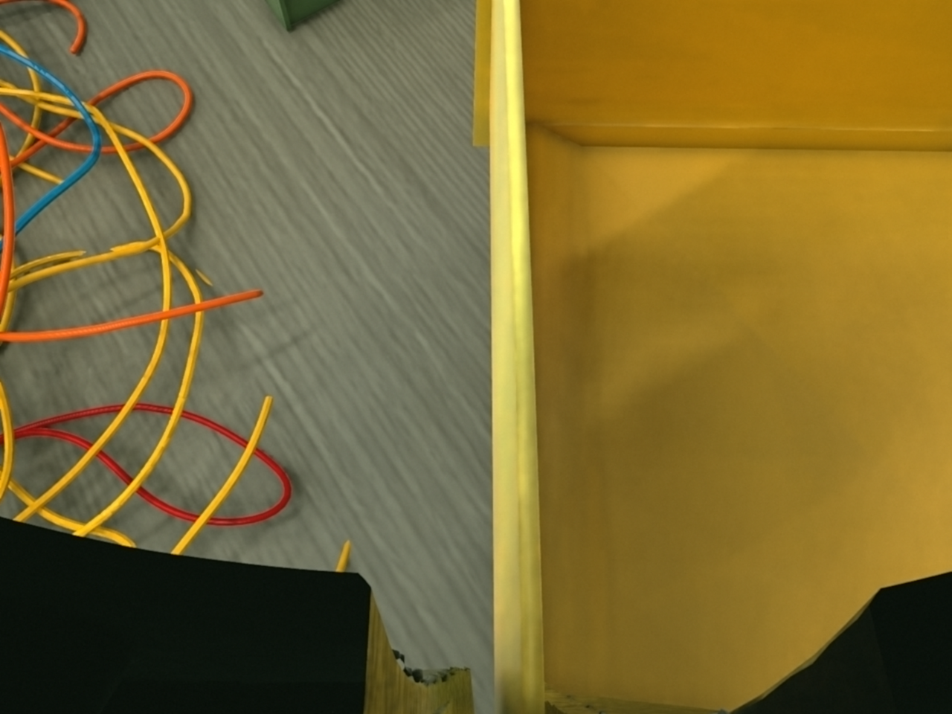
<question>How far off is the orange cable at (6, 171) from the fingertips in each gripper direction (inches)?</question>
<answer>Left by 4.0 inches, up by 2.5 inches, forward by 2.7 inches.</answer>
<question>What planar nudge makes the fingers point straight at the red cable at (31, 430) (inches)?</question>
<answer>Left by 4.3 inches, up by 0.1 inches.</answer>
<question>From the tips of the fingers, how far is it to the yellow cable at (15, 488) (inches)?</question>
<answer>4.9 inches.</answer>
